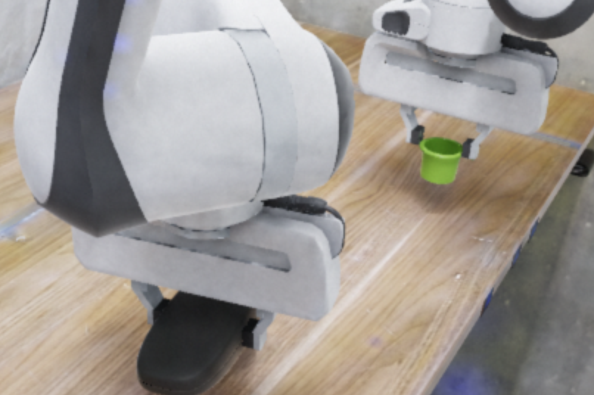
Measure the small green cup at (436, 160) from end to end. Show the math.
True span ≈ 4.1 cm
Endpoints: (421, 160), (459, 160)
Span in pixels = 459 - 421 = 38 px
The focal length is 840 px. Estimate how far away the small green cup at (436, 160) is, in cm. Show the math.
Depth = focal length * true span / span in pixels = 840 * 4.1 / 38 = 90.6 cm
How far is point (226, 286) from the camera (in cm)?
60.7
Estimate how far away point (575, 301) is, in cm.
151.9
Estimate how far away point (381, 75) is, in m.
0.894
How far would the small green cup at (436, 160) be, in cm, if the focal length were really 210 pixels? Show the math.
Depth = focal length * true span / span in pixels = 210 * 4.1 / 38 = 22.7 cm
